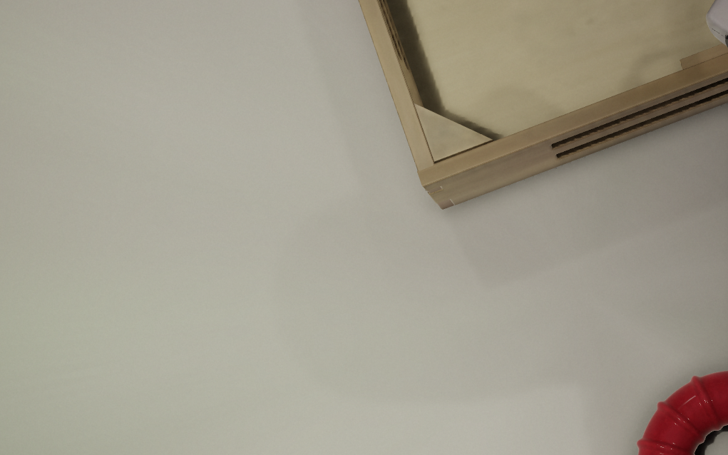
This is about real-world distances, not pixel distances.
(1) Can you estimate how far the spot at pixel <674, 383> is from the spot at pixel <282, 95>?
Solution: Estimated: 9.7 inches.
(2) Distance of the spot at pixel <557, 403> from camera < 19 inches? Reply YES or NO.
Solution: NO
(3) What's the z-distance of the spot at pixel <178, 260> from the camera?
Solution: Roughly 45.9 inches from the viewpoint.
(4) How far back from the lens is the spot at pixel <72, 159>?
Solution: It's roughly 46.8 inches from the lens.
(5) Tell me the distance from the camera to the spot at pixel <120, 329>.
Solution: Maybe 45.9 inches.
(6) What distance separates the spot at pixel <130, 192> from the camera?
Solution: Depth: 46.4 inches.
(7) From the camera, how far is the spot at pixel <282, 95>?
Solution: It's roughly 46.2 inches from the lens.
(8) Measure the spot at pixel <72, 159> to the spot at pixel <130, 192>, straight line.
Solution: approx 1.5 inches
